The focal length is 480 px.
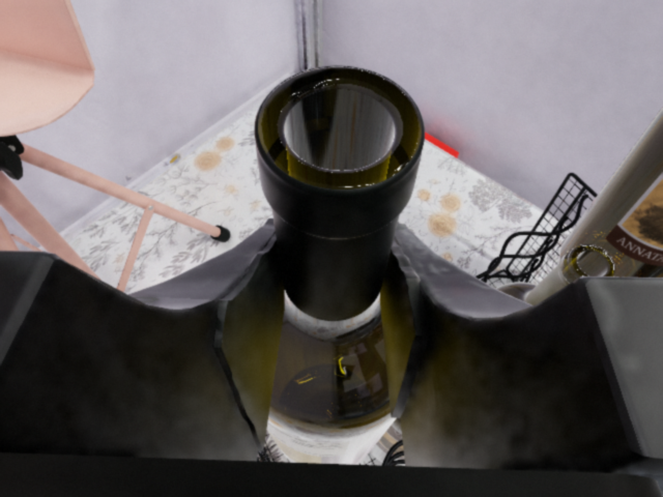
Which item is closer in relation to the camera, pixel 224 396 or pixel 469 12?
pixel 224 396

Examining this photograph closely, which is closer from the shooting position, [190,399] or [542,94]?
[190,399]

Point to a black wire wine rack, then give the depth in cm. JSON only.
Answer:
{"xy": [529, 233], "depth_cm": 42.0}

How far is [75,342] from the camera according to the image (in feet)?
0.119

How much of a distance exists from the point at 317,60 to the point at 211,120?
217mm

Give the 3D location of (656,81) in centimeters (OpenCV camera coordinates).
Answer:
(33.9, -17.4, 49.7)

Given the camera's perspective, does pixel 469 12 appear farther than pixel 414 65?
No

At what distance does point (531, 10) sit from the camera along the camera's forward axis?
53.8 cm

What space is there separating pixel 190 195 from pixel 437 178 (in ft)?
1.181

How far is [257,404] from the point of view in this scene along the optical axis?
108 mm

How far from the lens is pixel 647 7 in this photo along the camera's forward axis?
46.0 cm

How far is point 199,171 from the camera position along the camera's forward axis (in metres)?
0.706

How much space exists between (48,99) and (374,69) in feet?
2.191

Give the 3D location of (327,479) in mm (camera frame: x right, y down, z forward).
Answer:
(0, 12, 24)

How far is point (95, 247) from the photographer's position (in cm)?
63.7

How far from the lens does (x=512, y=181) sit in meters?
0.726

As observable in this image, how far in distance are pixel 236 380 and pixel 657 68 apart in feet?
1.881

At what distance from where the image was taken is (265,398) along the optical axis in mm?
119
